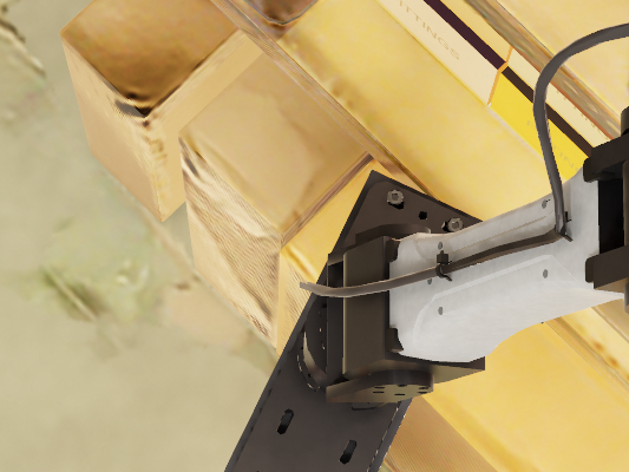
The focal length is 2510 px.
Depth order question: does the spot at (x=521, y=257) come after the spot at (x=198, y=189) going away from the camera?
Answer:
Nope
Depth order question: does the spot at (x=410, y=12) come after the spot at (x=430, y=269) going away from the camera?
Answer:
Yep
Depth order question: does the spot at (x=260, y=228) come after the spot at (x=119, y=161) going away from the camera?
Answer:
Nope
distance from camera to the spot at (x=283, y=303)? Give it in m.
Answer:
Measured from the camera, the spot at (x=283, y=303) is 2.25 meters away.
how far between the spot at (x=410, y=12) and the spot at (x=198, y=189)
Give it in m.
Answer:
The real-world distance between the spot at (x=410, y=12) and the spot at (x=198, y=189) is approximately 0.30 meters.
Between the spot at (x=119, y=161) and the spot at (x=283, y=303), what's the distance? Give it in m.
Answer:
The spot at (x=119, y=161) and the spot at (x=283, y=303) are 0.30 meters apart.
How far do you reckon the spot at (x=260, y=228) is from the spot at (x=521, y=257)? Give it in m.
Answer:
Going straight from the spot at (x=260, y=228) to the spot at (x=521, y=257) covers 0.91 meters.
